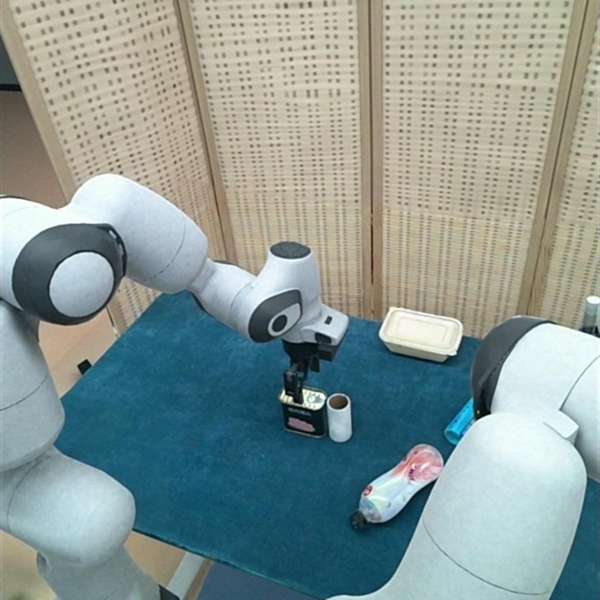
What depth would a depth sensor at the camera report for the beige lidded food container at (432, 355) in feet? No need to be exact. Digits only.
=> 4
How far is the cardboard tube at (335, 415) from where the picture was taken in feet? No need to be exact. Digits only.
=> 4
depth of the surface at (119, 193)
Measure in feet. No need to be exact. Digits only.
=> 2
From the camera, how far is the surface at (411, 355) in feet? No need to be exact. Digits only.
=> 4
